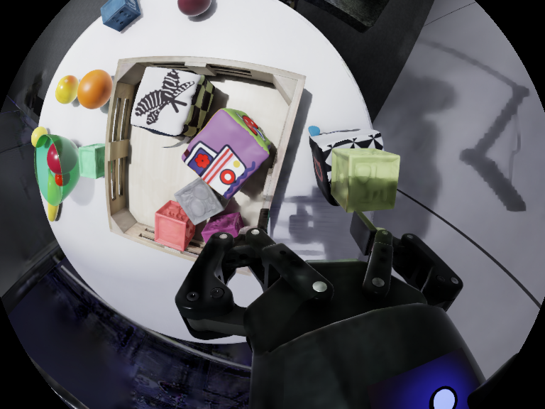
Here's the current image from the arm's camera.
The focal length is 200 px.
- farther target (the lime green block near (377, 170), the purple picture cube near (214, 150)): the purple picture cube
- the patterned cube near (174, 98) z-depth: 18.3 cm
- point (386, 57) distance to camera: 101.7 cm
- larger camera distance point (290, 126) or point (54, 225): point (54, 225)
